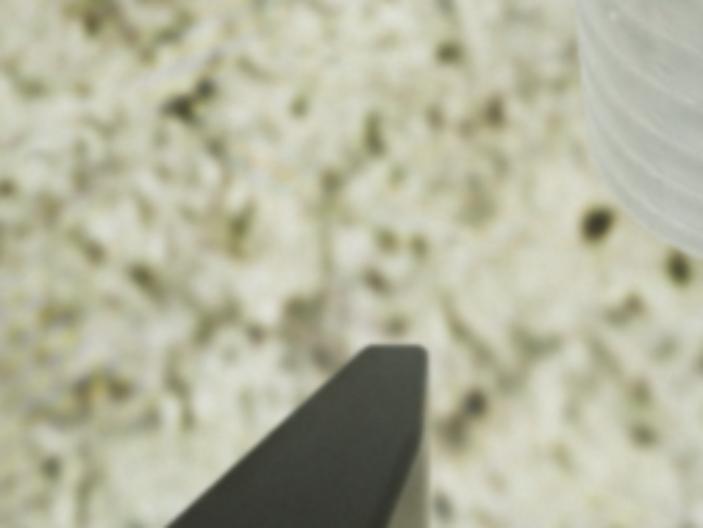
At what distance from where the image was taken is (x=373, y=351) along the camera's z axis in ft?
0.281

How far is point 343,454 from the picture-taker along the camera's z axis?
0.231 feet

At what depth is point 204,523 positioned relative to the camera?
0.063 m

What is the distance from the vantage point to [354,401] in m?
0.078

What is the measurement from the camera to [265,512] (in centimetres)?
6.4

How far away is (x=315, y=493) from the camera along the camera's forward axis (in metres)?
0.066

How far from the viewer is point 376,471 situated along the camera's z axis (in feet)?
0.224

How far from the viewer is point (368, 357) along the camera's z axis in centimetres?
8.5
